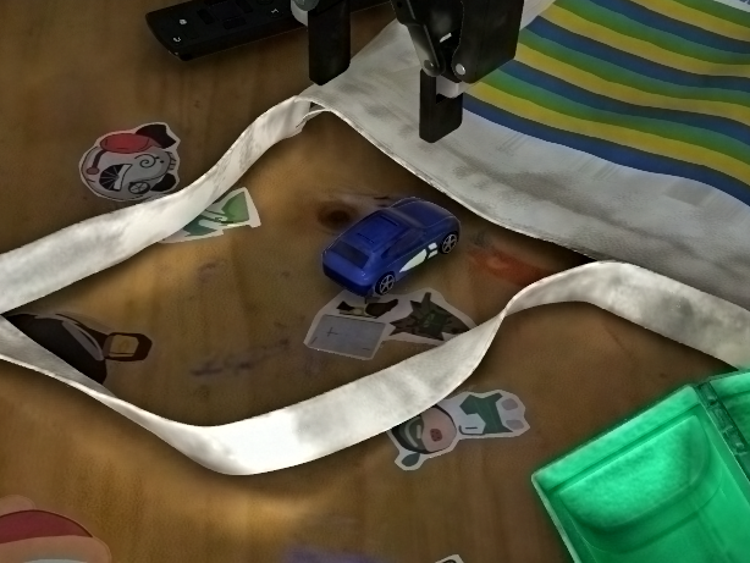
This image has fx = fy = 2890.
- How far back from the lens is the black remote at x=215, y=34, in m? Digits only.
= 1.45
- width of the blue toy car at x=406, y=238, in m? Digits only.
= 0.03
